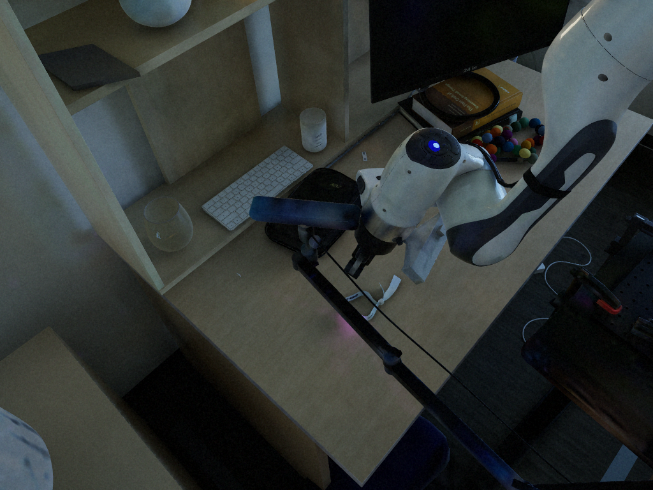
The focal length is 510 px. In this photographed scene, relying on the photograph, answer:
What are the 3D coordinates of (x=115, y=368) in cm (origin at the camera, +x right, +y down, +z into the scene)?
(-64.6, 37.8, 155.6)

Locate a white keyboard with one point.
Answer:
(288,162)

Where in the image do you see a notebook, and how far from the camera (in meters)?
[70,62], 0.762 meters

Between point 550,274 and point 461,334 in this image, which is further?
point 550,274

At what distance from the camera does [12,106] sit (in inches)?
36.15

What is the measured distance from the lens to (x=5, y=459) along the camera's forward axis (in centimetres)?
67.0

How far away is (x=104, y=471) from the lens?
2.988 feet

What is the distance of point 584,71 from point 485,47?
2.459ft

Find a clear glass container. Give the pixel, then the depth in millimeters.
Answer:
[159,223], 1041 millimeters

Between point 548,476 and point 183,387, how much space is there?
3.924 ft

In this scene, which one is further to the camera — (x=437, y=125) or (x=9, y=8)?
(x=437, y=125)

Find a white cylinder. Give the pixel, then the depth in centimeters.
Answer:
(308, 117), 124.5 centimeters

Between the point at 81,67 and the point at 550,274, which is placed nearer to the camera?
the point at 81,67

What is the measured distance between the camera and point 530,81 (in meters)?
1.48

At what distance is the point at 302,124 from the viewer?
1243 millimetres

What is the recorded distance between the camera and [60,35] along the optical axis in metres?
0.82

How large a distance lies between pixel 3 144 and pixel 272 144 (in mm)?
607

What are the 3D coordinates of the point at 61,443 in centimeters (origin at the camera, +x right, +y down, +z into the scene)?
(-49.2, 36.7, 94.3)

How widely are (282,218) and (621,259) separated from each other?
0.72m

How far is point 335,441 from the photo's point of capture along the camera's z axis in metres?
0.89

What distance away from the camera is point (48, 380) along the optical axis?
101.7 cm
